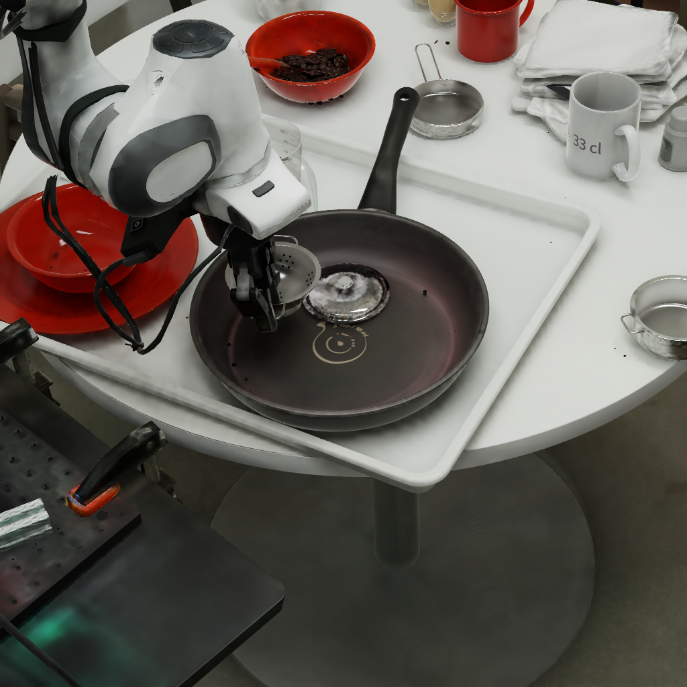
[request] How far does the surface at <544, 60> lie from the point of view of this shot?
[reply] 1.96m
[request] Tell me the distance between the camera and the folded towels @ <567, 51>.
[reply] 1.96m
[request] Give me the depth of the white mug @ <594, 137>.
[reply] 1.84m
